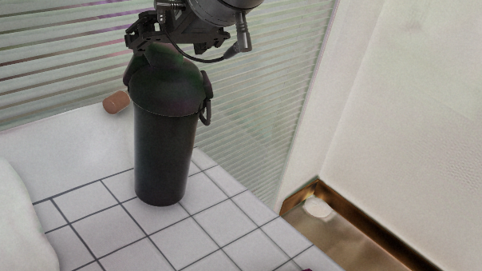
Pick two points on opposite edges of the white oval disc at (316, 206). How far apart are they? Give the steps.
Physical span ≈ 10.4 cm
Endpoints: (307, 199), (327, 215)
Span in pixels = √((327 - 307)² + (215 - 199)²) = 26 px
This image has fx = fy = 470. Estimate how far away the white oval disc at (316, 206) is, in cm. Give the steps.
Distance from the camera = focal length · physical span / span in pixels = 470 · 10.4 / 26 = 188.0 cm
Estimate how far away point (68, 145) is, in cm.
69.8
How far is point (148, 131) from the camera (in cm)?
56.4
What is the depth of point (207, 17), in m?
0.386
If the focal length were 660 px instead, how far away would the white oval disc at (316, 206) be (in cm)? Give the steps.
Distance from the camera = focal length · physical span / span in pixels = 660 · 10.4 / 26 = 264.0 cm
